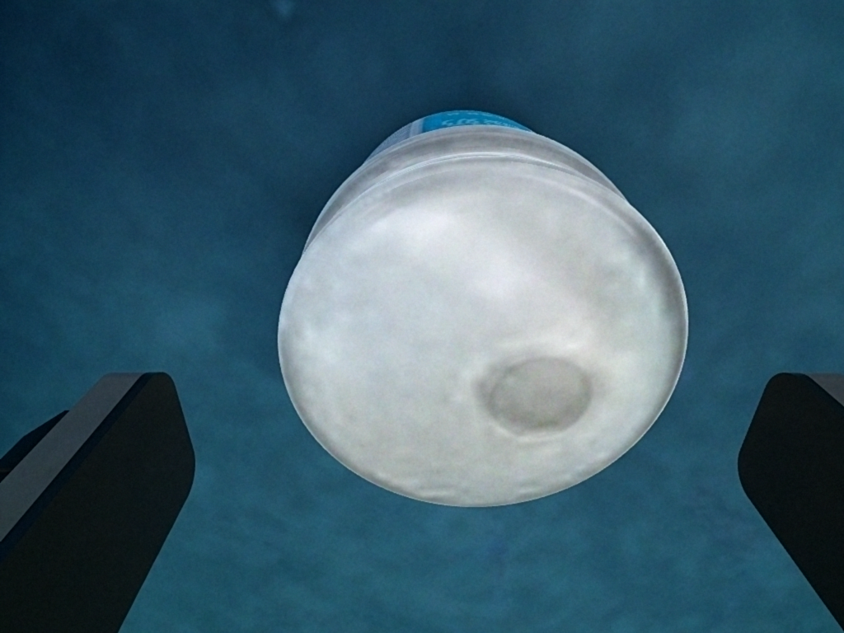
Tell me whether point 581,216 is left or right of the end effector.
right
What is the distance that the fingertips are from point 649,331 (cm)? A rough figure will do. Say it as you would aloud.
three centimetres
distance left right from fingers to point 646,274 (cm)? A rough figure will do. Say it as you would aloud.
right three centimetres
